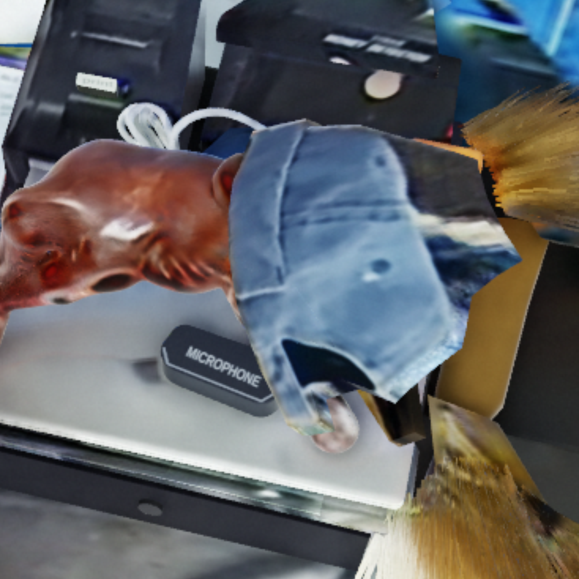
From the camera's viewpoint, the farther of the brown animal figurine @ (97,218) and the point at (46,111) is the point at (46,111).
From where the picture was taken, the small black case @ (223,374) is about 875 mm away.
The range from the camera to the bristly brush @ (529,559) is 865 mm.
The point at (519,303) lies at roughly 983 mm from the camera.
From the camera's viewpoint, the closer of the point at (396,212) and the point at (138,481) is the point at (396,212).
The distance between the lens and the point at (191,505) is 892 mm.
